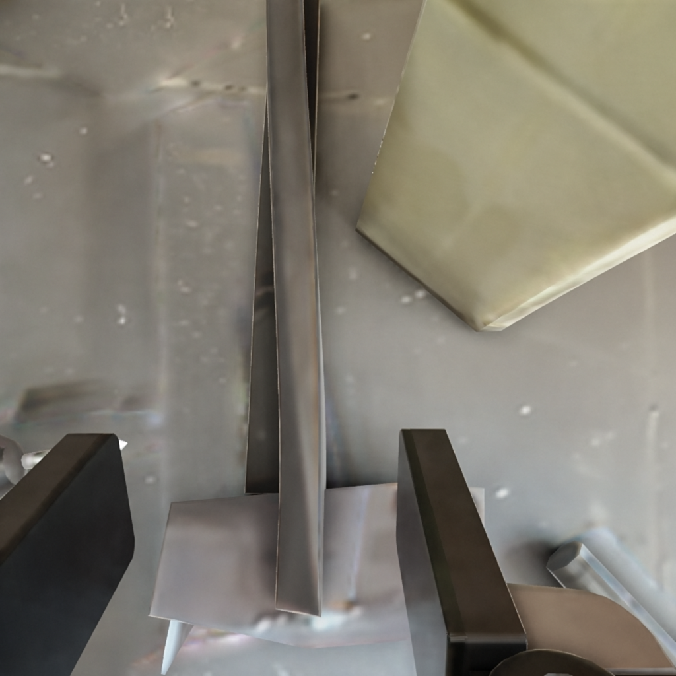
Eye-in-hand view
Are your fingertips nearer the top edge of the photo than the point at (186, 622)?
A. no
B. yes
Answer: B
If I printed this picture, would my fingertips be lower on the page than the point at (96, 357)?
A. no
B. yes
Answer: B
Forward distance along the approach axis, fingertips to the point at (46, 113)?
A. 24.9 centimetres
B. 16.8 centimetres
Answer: B
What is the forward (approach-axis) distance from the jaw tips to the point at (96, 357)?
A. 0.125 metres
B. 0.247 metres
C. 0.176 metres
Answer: A
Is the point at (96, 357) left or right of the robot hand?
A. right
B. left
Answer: B
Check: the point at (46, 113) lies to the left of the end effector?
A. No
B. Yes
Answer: B
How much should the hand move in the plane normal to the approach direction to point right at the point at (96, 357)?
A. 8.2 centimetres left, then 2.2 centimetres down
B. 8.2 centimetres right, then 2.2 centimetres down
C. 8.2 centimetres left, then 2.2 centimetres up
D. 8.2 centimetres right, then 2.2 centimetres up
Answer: A
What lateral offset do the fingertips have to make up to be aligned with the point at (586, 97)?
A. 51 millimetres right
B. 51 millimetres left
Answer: A
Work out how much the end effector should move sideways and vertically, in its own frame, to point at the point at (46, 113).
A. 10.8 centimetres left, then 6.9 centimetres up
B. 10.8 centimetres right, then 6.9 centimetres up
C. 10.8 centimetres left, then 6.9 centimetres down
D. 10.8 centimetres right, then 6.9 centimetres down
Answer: A
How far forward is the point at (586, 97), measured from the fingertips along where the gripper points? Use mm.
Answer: 19 millimetres.
